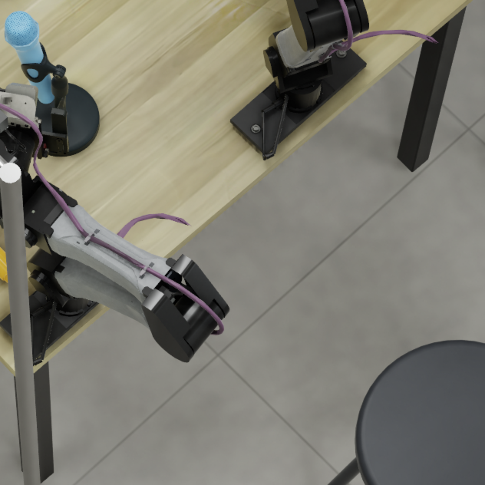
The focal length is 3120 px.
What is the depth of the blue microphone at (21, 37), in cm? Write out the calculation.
Physical span ≈ 4.6 cm
Opposite edges: (6, 40), (38, 35)
Span in the image = √((38 − 6)² + (40 − 35)²) = 32 px
Distance = focal length × physical span / span in the image = 3120 × 4.6 / 32 = 448.5 cm
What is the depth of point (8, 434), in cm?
518.0
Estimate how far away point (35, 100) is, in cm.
423.8
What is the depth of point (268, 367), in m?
5.222
